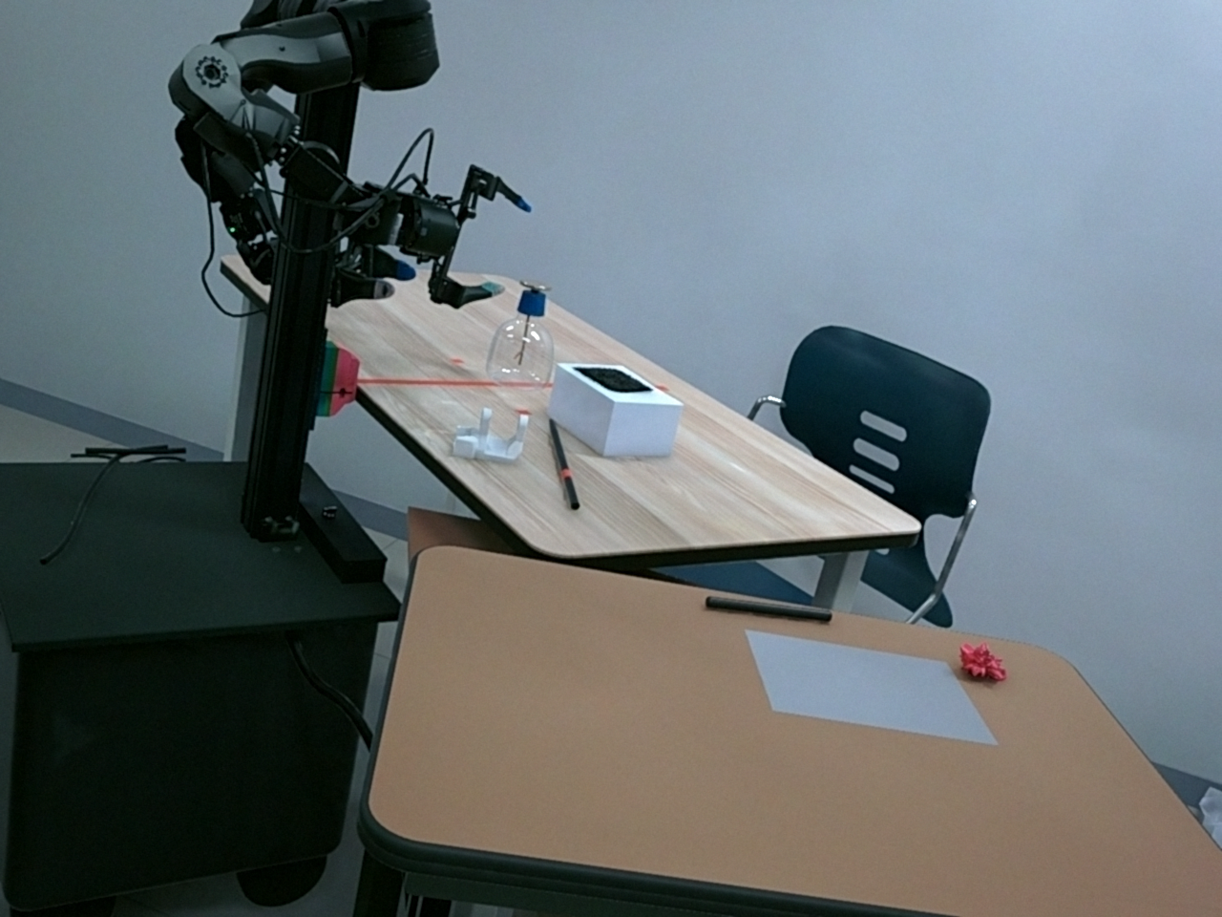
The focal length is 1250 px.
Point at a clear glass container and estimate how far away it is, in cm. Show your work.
Location: (525, 359)
Edge pixels: (513, 389), (531, 316)
Size in the image = √((531 - 513)² + (389 - 316)²) = 75 px
Physical size ≈ 10.9 cm
Depth = focal length × physical size / size in the image = 1250 × 10.9 / 75 = 181.7 cm
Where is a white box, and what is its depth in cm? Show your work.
Location: (590, 419)
Edge pixels: (550, 398), (678, 424)
Size in the image = √((678 - 550)² + (424 - 398)²) = 131 px
Physical size ≈ 18.8 cm
Depth = focal length × physical size / size in the image = 1250 × 18.8 / 131 = 179.4 cm
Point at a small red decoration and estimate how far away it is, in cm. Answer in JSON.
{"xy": [971, 660], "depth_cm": 122.3}
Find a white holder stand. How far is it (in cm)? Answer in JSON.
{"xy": [507, 453], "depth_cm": 153.6}
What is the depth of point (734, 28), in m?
2.448
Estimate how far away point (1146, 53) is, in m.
2.250
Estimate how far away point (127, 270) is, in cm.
301.1
